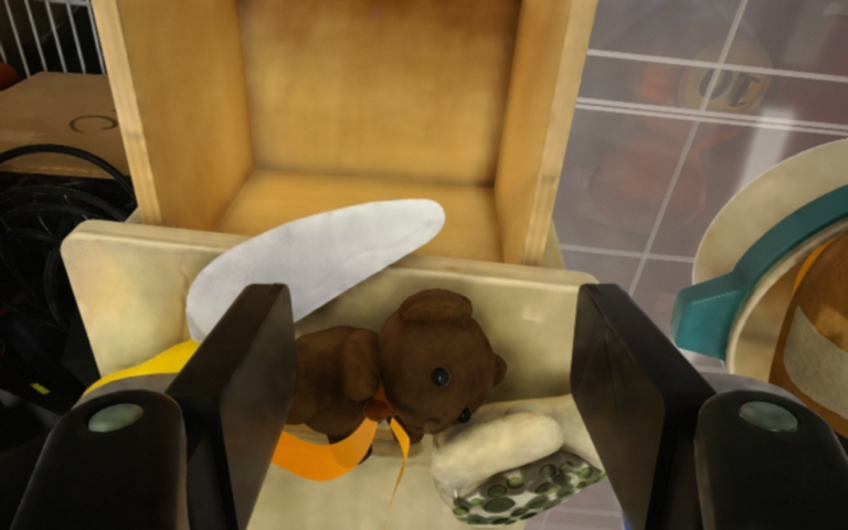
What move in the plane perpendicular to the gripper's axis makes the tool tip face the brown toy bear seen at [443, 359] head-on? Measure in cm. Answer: The alignment correction needed for the brown toy bear seen at [443, 359] in the end effector's frame is 0.3cm right and 2.1cm down.
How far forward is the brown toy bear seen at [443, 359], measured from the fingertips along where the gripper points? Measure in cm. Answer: Along the gripper's pointing direction, the brown toy bear seen at [443, 359] lies ahead of the fingertips by 2.5cm.
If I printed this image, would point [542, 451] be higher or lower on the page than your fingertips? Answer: Point [542, 451] is lower in the image.
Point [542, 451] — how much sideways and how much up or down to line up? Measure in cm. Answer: Pointing the fingers straight at point [542, 451] calls for a shift of 2.8cm right and 4.7cm down.
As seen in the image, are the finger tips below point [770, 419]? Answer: No.
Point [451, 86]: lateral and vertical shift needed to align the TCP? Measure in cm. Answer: Pointing the fingers straight at point [451, 86] calls for a shift of 0.9cm right and 3.6cm up.
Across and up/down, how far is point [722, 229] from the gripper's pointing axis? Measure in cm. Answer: To center point [722, 229] on the tool axis, the gripper moves 12.7cm right and 2.3cm down.
